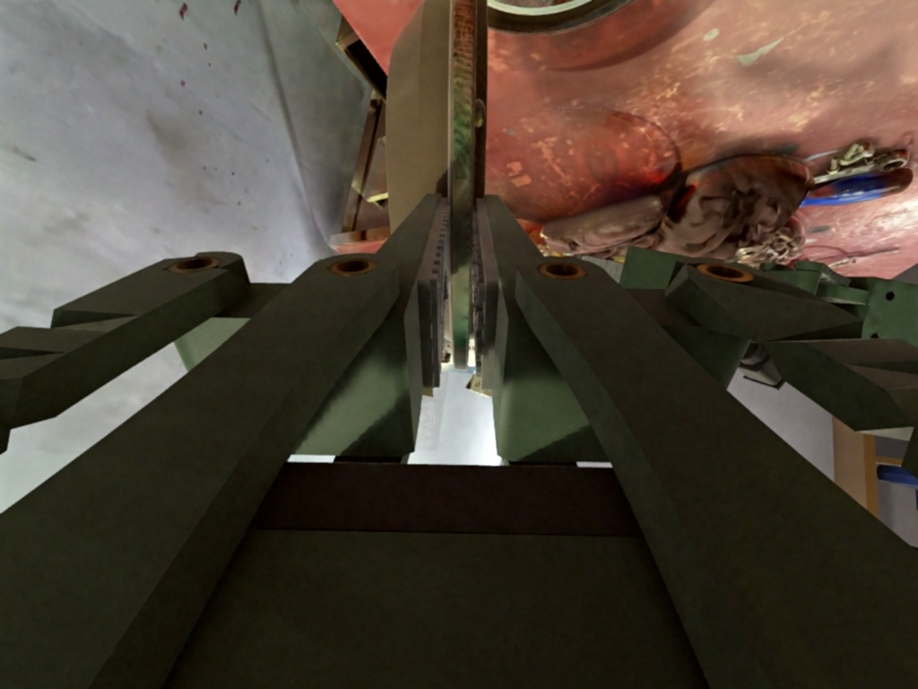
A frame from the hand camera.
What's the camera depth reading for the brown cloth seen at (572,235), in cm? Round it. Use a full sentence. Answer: The camera sees the brown cloth seen at (572,235) at a depth of 49 cm.
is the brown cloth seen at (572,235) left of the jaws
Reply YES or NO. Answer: NO
